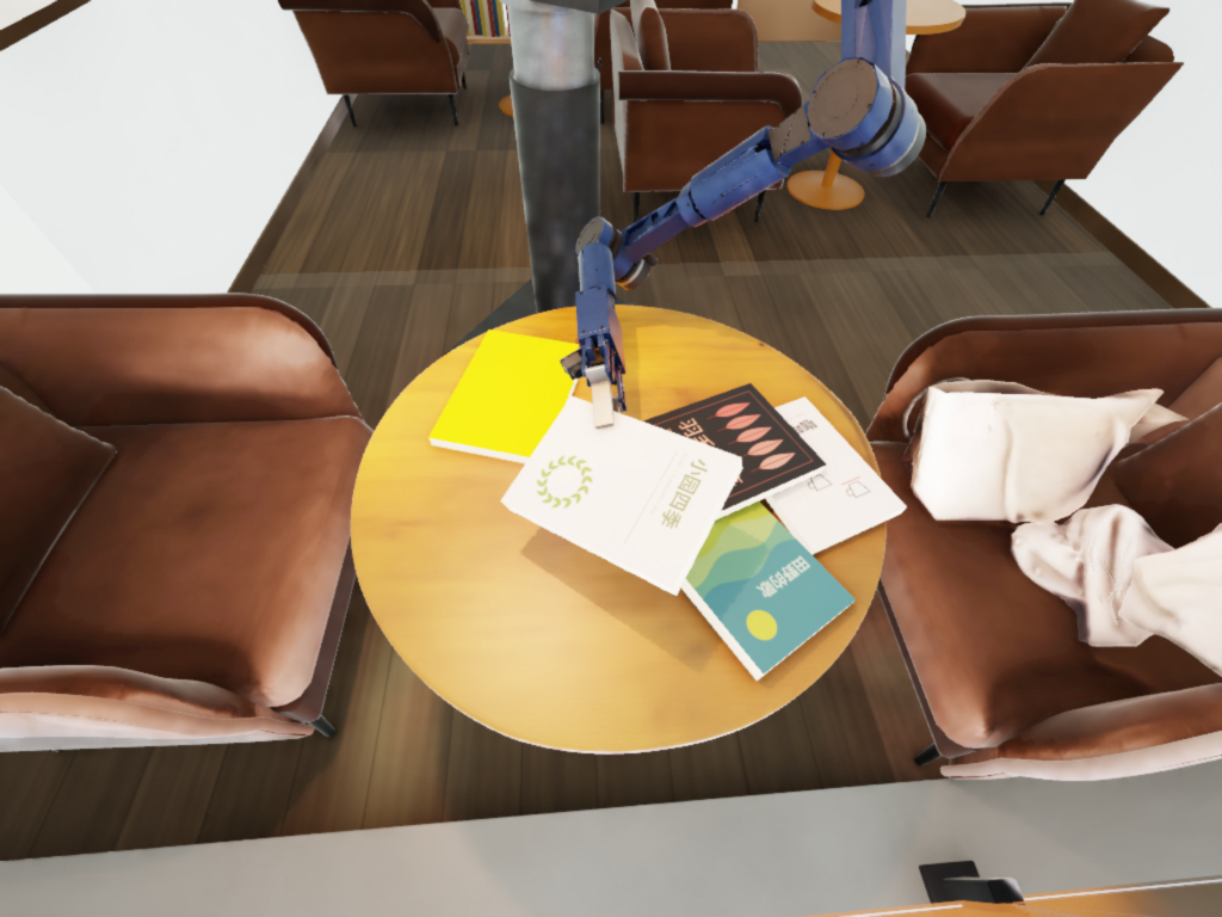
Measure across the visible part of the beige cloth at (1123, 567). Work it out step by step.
Physical span ≈ 24.0 cm
Edges: (1109, 645), (1134, 511)
Span in the image = √((1134 - 1109)² + (645 - 511)²) = 136 px
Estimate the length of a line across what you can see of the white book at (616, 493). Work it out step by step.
Physical span ≈ 15.3 cm
Edges: (587, 550), (652, 425)
Span in the image = √((652 - 587)² + (550 - 425)²) = 141 px
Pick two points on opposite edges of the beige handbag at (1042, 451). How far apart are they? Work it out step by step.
Physical span ≈ 25.2 cm
Edges: (1039, 521), (1046, 393)
Span in the image = √((1046 - 1039)² + (521 - 393)²) = 128 px
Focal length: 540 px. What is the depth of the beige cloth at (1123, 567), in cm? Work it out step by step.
Distance = focal length · physical span / span in the image = 540 · 24.0 / 136 = 95.3 cm
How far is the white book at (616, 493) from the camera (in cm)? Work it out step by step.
Distance = focal length · physical span / span in the image = 540 · 15.3 / 141 = 58.6 cm
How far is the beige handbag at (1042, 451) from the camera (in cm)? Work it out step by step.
Distance = focal length · physical span / span in the image = 540 · 25.2 / 128 = 106.3 cm
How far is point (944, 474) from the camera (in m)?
1.049
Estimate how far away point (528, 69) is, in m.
0.886
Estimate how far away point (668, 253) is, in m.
2.351
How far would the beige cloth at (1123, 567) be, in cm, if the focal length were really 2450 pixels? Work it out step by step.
Distance = focal length · physical span / span in the image = 2450 · 24.0 / 136 = 432.4 cm
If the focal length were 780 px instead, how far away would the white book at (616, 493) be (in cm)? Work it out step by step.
Distance = focal length · physical span / span in the image = 780 · 15.3 / 141 = 84.6 cm
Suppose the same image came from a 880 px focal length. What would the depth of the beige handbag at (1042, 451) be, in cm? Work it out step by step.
Distance = focal length · physical span / span in the image = 880 · 25.2 / 128 = 173.2 cm
